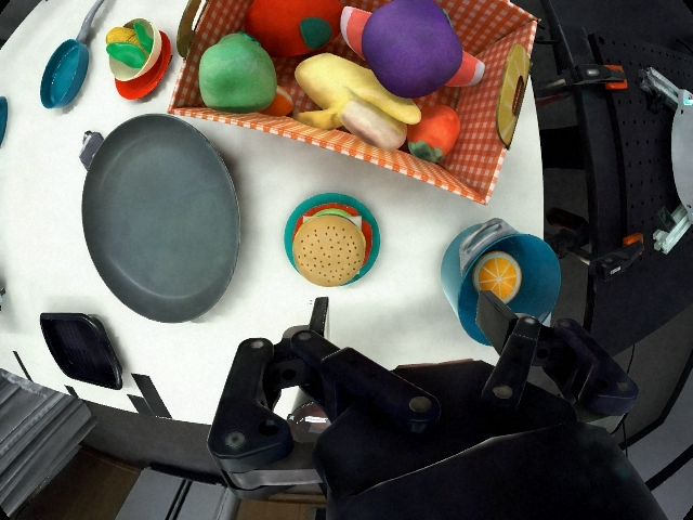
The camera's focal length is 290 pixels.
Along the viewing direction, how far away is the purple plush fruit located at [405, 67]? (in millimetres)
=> 161 mm
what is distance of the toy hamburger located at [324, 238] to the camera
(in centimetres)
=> 24 cm
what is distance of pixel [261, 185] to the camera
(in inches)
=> 12 in
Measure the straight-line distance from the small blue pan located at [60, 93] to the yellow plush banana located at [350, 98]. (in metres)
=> 0.48 m
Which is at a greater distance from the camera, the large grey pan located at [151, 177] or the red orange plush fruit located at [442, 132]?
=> The large grey pan
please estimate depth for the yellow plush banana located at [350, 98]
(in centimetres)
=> 21 cm
